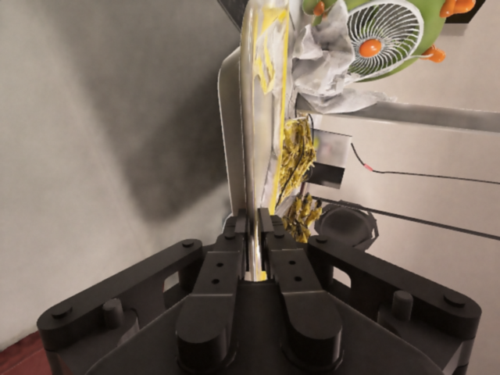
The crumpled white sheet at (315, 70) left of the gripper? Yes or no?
No.
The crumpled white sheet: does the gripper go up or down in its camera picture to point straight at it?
Up.
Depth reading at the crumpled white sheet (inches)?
Around 18 inches.
